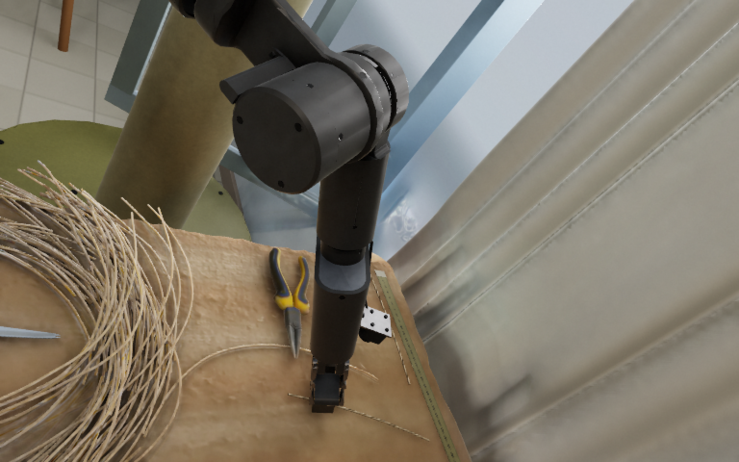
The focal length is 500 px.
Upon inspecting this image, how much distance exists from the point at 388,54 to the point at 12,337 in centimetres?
37.2

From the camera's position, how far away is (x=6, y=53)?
5.349ft

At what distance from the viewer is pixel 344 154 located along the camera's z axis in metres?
0.270

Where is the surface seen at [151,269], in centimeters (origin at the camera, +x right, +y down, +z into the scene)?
(-23.3, 4.2, 53.1)

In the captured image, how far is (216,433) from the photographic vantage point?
45.5 centimetres

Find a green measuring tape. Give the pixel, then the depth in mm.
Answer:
[441,430], 620 mm

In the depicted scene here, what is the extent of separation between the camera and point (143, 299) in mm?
484

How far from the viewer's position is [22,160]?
95.9cm

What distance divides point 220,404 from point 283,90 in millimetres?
346

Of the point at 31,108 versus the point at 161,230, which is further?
the point at 31,108

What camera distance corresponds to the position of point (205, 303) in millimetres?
543

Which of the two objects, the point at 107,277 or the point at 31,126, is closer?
the point at 107,277

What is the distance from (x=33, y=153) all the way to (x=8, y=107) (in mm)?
690

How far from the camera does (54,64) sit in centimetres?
173.0

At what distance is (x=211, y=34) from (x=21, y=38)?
6.237ft

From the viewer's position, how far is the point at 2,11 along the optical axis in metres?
1.755

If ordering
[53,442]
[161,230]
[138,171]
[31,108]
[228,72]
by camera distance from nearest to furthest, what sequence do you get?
[53,442] → [161,230] → [228,72] → [138,171] → [31,108]

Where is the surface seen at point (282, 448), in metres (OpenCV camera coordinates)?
(-0.085, 0.211, 0.483)
